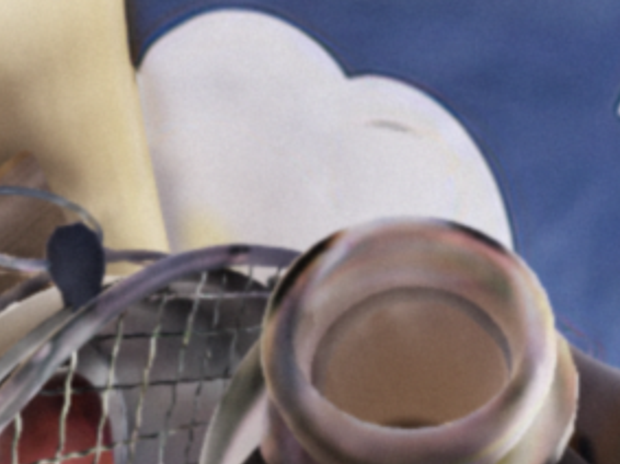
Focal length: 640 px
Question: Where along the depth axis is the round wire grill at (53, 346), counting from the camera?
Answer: around 12.9 cm

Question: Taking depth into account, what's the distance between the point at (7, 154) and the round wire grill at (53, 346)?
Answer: around 20.3 cm

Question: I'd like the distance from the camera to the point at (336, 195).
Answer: around 34.1 cm

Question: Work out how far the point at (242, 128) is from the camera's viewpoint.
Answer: around 35.5 cm

